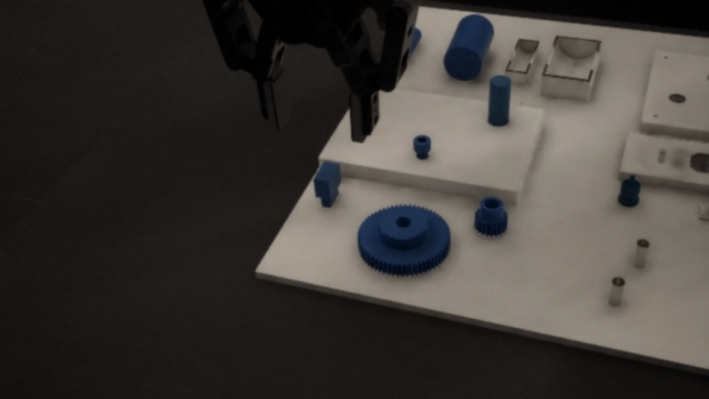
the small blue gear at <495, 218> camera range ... 598 mm.
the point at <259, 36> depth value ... 547 mm.
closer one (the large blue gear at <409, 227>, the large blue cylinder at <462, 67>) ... The large blue gear.
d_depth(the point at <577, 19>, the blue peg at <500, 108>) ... 170 mm.
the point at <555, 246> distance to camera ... 593 mm.
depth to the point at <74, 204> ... 671 mm.
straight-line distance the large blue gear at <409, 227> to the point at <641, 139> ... 206 mm.
